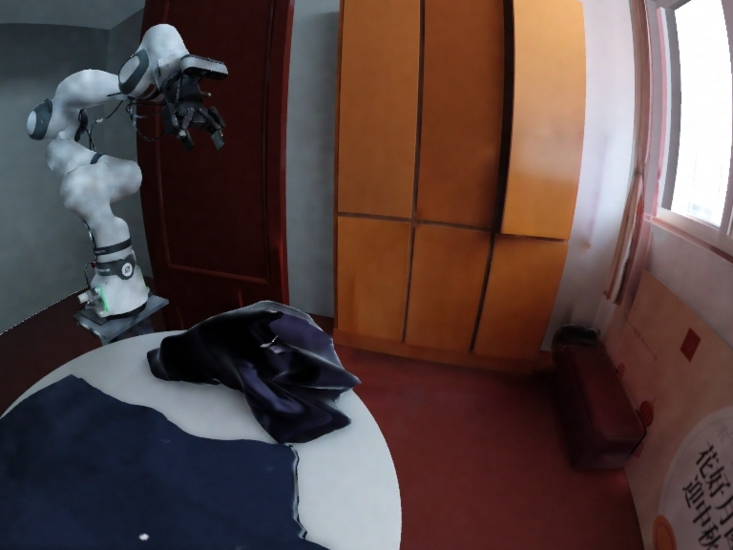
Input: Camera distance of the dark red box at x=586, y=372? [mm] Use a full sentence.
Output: The distance from the camera to the dark red box at x=586, y=372 comes out to 1260 mm.
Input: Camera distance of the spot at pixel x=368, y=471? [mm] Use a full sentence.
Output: The distance from the camera to the spot at pixel x=368, y=471 comes out to 400 mm.
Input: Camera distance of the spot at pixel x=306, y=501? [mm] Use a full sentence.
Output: The distance from the camera to the spot at pixel x=306, y=501 comes out to 346 mm.
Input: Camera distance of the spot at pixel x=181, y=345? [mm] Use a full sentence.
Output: The distance from the camera to the spot at pixel x=181, y=345 comes out to 507 mm.
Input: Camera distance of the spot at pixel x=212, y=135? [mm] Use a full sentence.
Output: The distance from the camera to the spot at pixel x=212, y=135 comes out to 580 mm.
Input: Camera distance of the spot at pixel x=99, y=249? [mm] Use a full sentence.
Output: The distance from the camera to the spot at pixel x=99, y=249 comes out to 608 mm.
